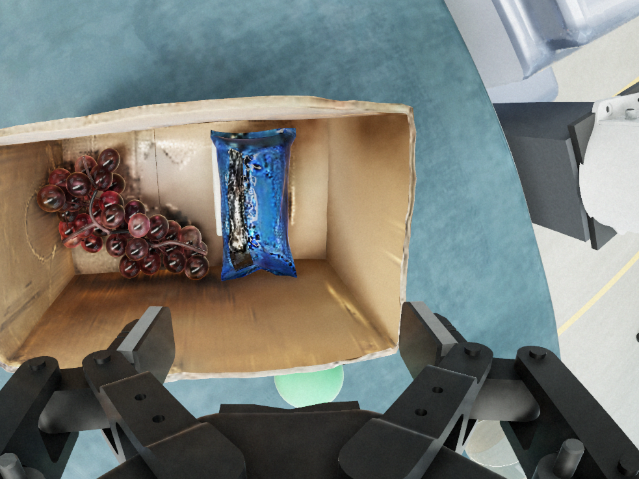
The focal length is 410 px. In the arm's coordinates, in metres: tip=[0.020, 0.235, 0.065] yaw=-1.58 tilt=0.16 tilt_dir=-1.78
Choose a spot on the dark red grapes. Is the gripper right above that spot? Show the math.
Dark red grapes: pixel (132, 222)
Where the gripper would land: (253, 233)
Offset right in the image ≈ -0.086 m
Offset up in the image ≈ 0.011 m
Image right, in the arm's axes = (cos(yaw), sin(yaw)) = (cos(-1.58), sin(-1.58)) = (-0.009, -1.000)
Image up, in the arm's axes = (-sin(yaw), cos(yaw)) = (1.000, -0.009)
Move = offset right × image right + offset up × image up = -0.086 × (-0.009, -1.000) + 0.011 × (1.000, -0.009) = (0.012, 0.086) m
Target = tip + move = (0.020, 0.235) + (0.012, 0.086) = (0.032, 0.321) m
Length of the move = √(0.012² + 0.086²) = 0.087 m
Lined up (within 0.02 m)? 0.087 ≥ 0.02, so no
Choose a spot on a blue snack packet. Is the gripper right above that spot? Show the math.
Blue snack packet: pixel (241, 181)
Where the gripper would land: (253, 233)
Offset right in the image ≈ -0.007 m
Offset up in the image ≈ 0.037 m
Image right, in the arm's axes = (cos(yaw), sin(yaw)) = (cos(-1.58), sin(-1.58)) = (-0.009, -1.000)
Image up, in the arm's axes = (-sin(yaw), cos(yaw)) = (1.000, -0.009)
Move = offset right × image right + offset up × image up = -0.007 × (-0.009, -1.000) + 0.037 × (1.000, -0.009) = (0.037, 0.007) m
Target = tip + move = (0.020, 0.235) + (0.037, 0.007) = (0.057, 0.242) m
Length of the move = √(0.037² + 0.007²) = 0.038 m
Lined up (within 0.02 m)? 0.038 ≥ 0.02, so no
